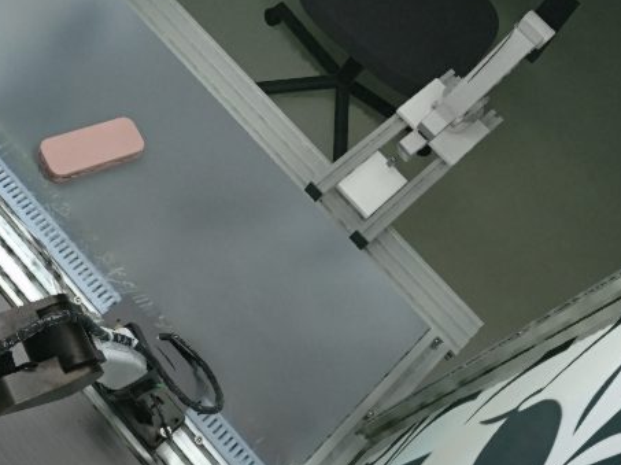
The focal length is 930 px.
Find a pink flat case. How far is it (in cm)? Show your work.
Position in the image: (84, 146)
Endpoints: (41, 164), (140, 135)
Size in the image = sqrt((140 - 41)^2 + (164 - 135)^2) = 103 px
Physical size ≈ 16.8 cm
Depth = focal length * physical size / size in the image = 930 * 16.8 / 103 = 151.7 cm
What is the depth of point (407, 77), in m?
2.213
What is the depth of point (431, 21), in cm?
234.3
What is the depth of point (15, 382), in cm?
88.7
